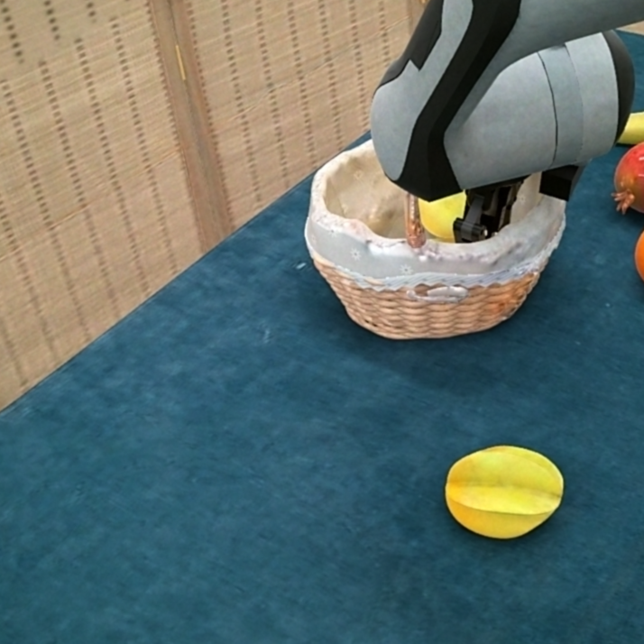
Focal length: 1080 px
1. Give the depth of the ribbed yellow fruit at <483, 483> relative to the camera. Round it. Tell me briefly.
It's roughly 0.80 metres from the lens.
2. does the spot at pixel <264, 203> sit closer to the lens than the spot at pixel <507, 149> does
No
3. How far is the spot at pixel <370, 190> from where the picture was taken? Round it. Tell me briefly.
About 1.05 metres from the camera.
4. Compute the depth of the spot at pixel <545, 64> in camera coordinates. Round it. Tell me briefly.
Around 0.72 metres.
5. Calculate the distance from the spot at pixel <490, 196> to the ribbed yellow fruit at <483, 483>. Round it. Tell me briefly.
Roughly 0.26 metres in a straight line.
